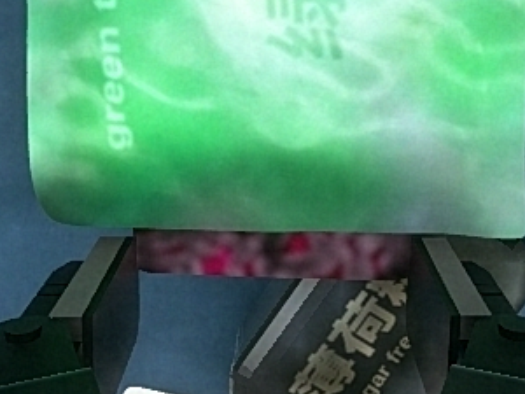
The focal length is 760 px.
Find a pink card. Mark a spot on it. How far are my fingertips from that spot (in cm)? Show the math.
Where the fingertips would meet: at (275, 288), depth ~ 15.2 cm
Pink card: at (156, 258), depth ~ 15.0 cm
Forward = object depth - fingertip depth = 15.0 - 15.2 = -0.2 cm
Right of the fingertips ~ -2.3 cm
Down from the fingertips ~ -0.6 cm
Straight-line distance = sqrt(forward**2 + right**2 + down**2) = sqrt((-0.2)**2 + (-2.3)**2 + (-0.6)**2) = 2.4 cm
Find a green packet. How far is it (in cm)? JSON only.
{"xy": [375, 90], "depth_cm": 14.3}
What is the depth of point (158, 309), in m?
0.20
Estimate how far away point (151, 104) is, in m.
0.14
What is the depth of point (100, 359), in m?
0.12
